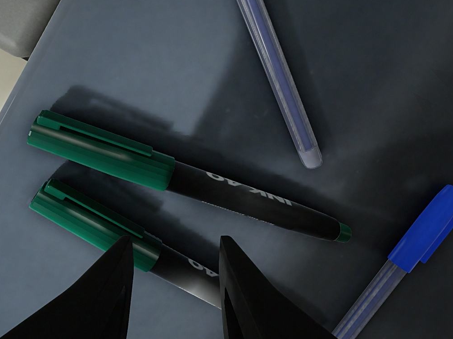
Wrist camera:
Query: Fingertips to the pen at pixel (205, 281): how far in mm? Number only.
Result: 43
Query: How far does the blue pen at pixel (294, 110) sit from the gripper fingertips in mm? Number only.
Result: 70
